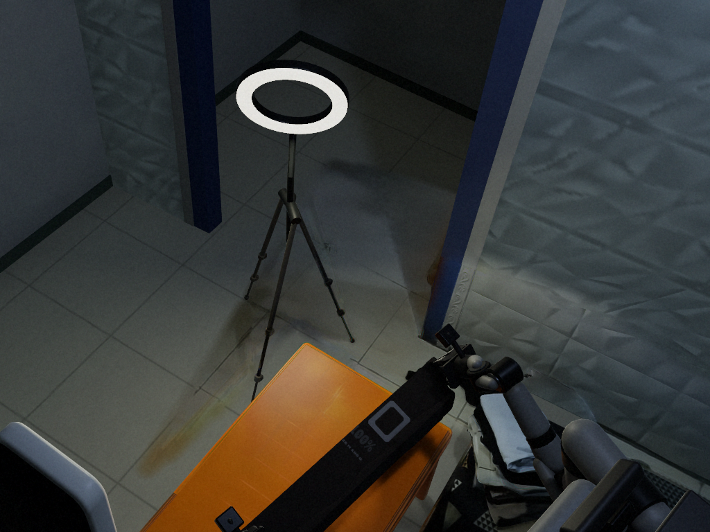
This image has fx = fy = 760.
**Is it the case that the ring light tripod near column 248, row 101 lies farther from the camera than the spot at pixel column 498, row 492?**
Nope

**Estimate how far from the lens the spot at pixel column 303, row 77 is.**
1.81 m

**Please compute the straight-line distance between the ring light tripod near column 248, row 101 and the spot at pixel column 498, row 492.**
1.35 m

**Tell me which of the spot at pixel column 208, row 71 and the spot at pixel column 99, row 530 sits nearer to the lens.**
The spot at pixel column 99, row 530

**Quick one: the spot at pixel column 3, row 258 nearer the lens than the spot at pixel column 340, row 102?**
Nope

